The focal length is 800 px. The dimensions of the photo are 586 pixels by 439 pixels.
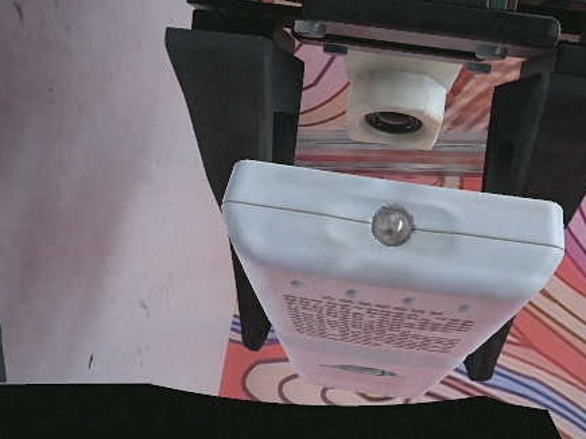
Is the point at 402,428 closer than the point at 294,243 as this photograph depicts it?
Yes

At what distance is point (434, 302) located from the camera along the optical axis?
0.119 metres

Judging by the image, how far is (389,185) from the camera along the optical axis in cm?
11.5

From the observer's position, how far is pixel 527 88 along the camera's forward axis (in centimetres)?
17.1

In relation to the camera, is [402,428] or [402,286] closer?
[402,428]

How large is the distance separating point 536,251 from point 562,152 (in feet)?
0.200

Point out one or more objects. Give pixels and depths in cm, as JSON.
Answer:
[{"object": "white remote control", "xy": [344, 237], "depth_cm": 11.4}]

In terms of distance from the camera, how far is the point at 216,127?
0.174 meters

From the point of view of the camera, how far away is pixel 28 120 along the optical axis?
1.055ft

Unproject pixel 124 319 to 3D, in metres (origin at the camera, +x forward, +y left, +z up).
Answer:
(0.432, 0.090, -0.054)

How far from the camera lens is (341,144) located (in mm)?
857

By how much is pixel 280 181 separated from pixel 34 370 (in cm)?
24.7

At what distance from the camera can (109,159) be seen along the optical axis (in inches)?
16.00

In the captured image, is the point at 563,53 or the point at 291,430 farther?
the point at 563,53

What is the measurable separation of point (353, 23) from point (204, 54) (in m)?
0.031

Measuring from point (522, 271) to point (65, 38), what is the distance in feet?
0.943

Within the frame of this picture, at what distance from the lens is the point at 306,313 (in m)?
0.144

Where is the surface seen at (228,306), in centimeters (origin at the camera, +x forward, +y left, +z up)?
(68.1, 5.4, -7.4)
